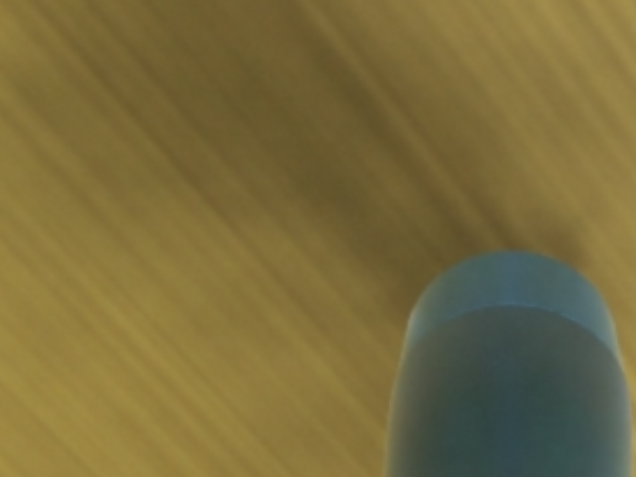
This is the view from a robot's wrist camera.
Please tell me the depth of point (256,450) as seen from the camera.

about 259 millimeters

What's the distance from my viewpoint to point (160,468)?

about 263 millimeters

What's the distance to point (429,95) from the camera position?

about 227 millimeters

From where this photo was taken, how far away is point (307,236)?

about 240 millimeters

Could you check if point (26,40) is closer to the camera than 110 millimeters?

no

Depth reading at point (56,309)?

about 250 millimeters

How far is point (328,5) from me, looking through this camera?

about 223 millimeters

